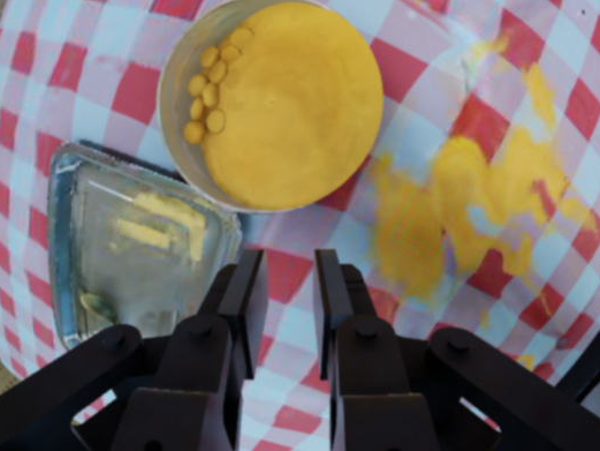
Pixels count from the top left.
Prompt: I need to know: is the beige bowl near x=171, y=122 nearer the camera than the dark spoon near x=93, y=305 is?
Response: Yes.

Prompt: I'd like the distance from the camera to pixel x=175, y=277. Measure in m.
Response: 0.240 metres.

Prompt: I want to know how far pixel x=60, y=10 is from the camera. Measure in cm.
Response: 17.2 centimetres.

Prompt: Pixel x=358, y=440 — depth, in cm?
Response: 3.1 centimetres.

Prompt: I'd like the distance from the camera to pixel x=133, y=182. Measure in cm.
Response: 21.8 centimetres.

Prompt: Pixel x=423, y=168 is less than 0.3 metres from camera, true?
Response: Yes.

